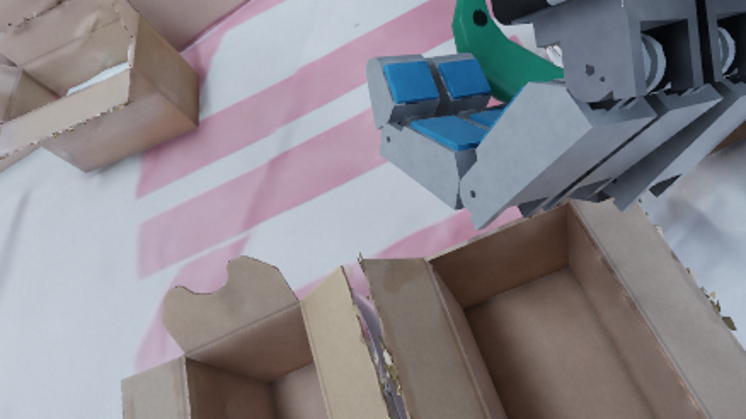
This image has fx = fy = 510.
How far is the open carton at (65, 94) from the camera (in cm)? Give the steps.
Real size ≈ 24.4 cm
Edges: (3, 126), (168, 42)
Size in the image = √((168 − 3)² + (126 − 42)²) = 185 px
Distance = focal length × real size ÷ size in the image = 510 × 24.4 ÷ 185 = 67.3 cm
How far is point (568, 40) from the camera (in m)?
0.13
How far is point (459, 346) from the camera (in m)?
0.33
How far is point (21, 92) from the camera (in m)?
0.72
